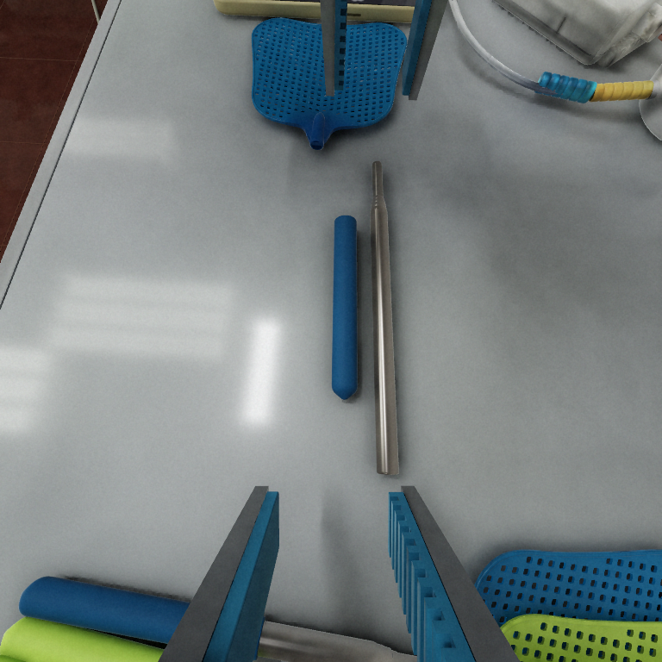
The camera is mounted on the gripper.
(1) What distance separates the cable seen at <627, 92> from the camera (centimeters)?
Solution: 18.6
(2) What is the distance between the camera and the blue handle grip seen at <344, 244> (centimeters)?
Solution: 16.3
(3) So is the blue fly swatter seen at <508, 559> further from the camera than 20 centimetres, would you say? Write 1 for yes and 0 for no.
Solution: 0
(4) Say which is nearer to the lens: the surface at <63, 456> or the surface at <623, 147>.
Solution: surface at <63, 456>
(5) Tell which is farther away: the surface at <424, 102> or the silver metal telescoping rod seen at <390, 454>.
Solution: surface at <424, 102>
